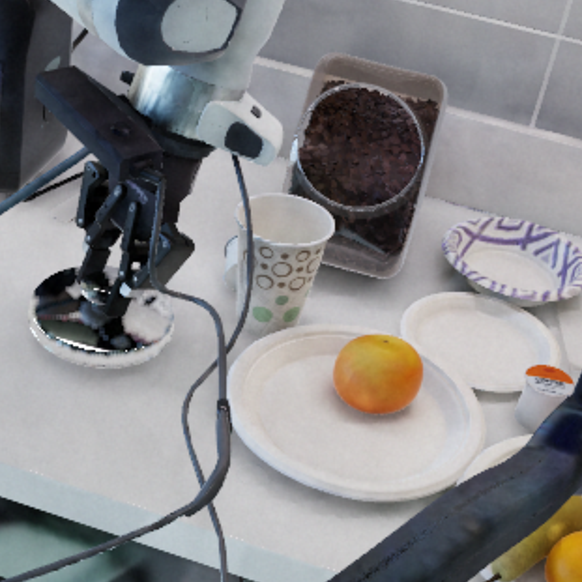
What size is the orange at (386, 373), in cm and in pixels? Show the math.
Actual span ~ 7.6 cm
Edge pixels: (333, 373), (422, 373)
Span in the image = 422 - 333 = 89 px
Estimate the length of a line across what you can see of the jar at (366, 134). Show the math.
Actual span ~ 19.6 cm
Edge pixels: (334, 265), (384, 63)
Span in the image = sqrt((384 - 334)**2 + (265 - 63)**2) = 208 px
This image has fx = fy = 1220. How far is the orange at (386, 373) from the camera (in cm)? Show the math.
Distance = focal length * actual span / span in the image = 1220 * 7.6 / 89 = 104.2 cm
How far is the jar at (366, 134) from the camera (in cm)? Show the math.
Distance = focal length * actual span / span in the image = 1220 * 19.6 / 208 = 115.0 cm
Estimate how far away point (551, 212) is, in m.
1.326
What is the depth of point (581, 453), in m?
0.451
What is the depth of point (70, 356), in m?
1.046
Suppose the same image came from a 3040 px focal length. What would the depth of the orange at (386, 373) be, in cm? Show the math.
Distance = focal length * actual span / span in the image = 3040 * 7.6 / 89 = 259.6 cm
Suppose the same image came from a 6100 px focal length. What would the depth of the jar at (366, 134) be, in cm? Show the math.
Distance = focal length * actual span / span in the image = 6100 * 19.6 / 208 = 574.8 cm
